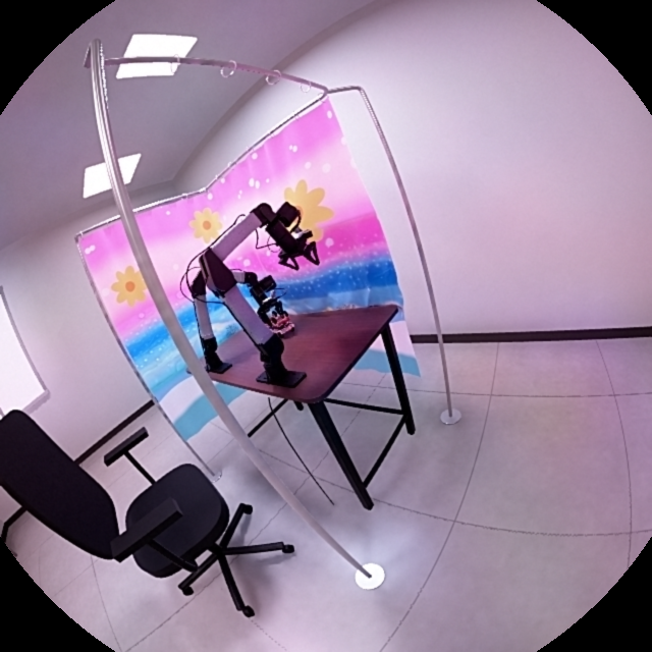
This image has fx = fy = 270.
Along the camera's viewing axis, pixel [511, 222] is 1.30 m out.
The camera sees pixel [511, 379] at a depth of 1.35 m.
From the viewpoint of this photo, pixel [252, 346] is 1.26 m away.
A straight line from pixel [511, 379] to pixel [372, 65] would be 2.27 m long.
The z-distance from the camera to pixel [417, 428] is 1.36 m.
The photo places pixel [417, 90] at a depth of 1.17 m.
